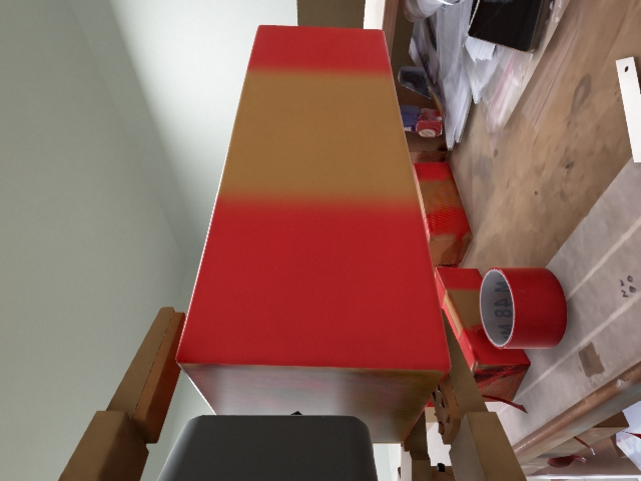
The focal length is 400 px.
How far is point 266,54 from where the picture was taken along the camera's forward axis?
0.619ft

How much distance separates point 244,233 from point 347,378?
5.1cm

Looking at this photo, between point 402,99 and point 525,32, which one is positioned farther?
point 402,99

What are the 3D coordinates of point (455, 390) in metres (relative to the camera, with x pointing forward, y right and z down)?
(0.099, 0.034, 0.038)

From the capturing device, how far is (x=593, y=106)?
1.187ft

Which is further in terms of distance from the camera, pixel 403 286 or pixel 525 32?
pixel 525 32

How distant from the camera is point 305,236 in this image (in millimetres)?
119

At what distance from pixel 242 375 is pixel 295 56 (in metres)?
0.15

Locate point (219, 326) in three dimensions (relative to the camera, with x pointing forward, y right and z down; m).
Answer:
(0.100, -0.025, 0.022)

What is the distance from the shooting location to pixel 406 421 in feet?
0.43

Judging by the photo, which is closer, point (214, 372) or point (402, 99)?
point (214, 372)

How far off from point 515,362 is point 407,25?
0.81m

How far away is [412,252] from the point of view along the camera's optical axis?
0.12 m

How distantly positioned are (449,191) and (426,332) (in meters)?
0.65

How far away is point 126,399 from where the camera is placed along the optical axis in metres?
0.10

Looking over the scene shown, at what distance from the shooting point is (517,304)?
1.313ft

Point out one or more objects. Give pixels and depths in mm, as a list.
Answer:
- red tape roll [538, 317]: 399 mm
- taped box [281, 233]: 120 mm

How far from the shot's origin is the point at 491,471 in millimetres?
80
